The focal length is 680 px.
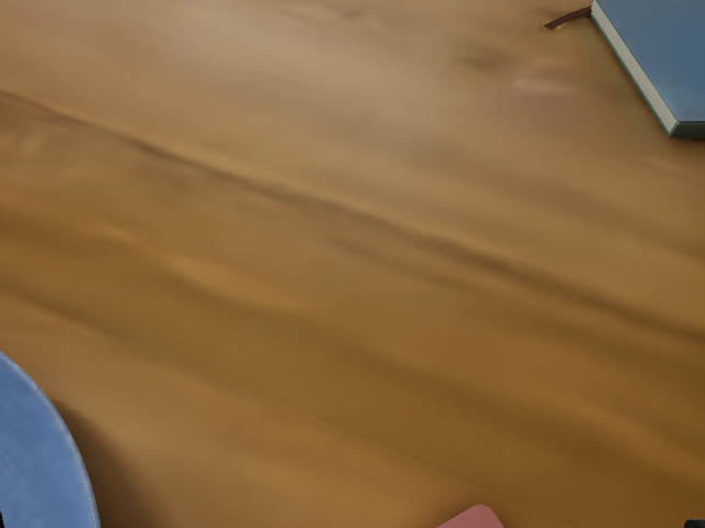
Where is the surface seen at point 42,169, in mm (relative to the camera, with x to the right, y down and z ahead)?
(-163, -50, 358)

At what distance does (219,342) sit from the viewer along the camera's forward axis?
1.006 feet

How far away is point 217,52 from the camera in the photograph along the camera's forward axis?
1.434ft

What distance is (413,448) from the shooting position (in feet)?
0.94

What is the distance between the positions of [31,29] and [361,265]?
0.27 m

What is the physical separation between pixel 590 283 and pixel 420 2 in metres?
0.26

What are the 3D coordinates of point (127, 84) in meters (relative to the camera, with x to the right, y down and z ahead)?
(-0.136, -0.109, 0.408)

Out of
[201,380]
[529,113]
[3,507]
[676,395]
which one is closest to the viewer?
[3,507]

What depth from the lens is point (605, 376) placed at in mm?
318

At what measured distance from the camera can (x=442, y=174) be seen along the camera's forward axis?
1.279 ft

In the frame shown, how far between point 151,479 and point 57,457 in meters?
0.04

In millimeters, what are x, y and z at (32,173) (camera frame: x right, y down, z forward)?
(-168, -48, 356)

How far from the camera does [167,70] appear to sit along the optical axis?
1.378ft

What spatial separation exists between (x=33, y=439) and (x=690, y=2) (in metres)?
0.53

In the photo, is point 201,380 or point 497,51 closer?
point 201,380

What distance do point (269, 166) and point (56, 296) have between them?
5.14 inches

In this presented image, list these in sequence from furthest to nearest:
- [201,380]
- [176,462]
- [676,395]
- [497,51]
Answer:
[497,51]
[676,395]
[201,380]
[176,462]

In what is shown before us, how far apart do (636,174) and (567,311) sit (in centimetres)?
12.3

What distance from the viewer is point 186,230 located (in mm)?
344

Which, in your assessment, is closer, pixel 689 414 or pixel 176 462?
pixel 176 462

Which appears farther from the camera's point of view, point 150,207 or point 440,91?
point 440,91

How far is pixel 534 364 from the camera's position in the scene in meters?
0.32

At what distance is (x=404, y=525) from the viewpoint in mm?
266
